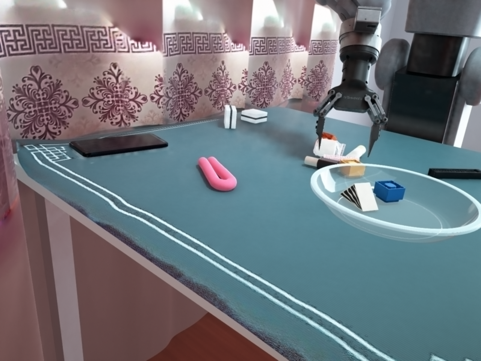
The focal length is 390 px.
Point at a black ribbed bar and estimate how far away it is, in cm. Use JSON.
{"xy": [471, 172], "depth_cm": 72.9}
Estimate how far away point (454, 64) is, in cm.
95.2
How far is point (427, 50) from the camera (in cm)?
96.4
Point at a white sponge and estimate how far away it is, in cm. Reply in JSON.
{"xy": [228, 122], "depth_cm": 92.7}
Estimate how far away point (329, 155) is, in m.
0.724
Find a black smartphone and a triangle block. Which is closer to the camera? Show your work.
Black smartphone: at (111, 145), depth: about 71.7 cm
Triangle block: at (365, 197), depth: about 56.0 cm
Compare the depths: 56.0 < 71.7
Closer to the camera: triangle block
